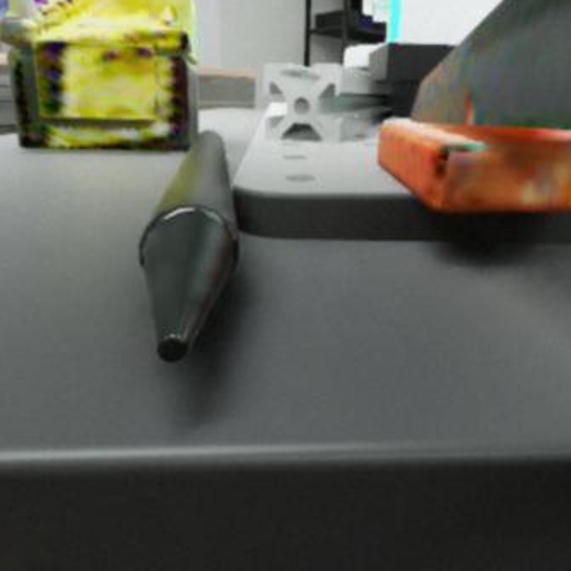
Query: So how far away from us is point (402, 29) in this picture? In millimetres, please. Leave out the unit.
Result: 176
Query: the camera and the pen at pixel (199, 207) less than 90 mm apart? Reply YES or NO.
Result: YES.
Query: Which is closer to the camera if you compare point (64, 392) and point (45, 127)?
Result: point (64, 392)
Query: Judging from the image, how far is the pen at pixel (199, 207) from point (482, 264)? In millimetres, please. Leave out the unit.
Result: 43
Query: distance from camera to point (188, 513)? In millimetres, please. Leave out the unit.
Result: 33
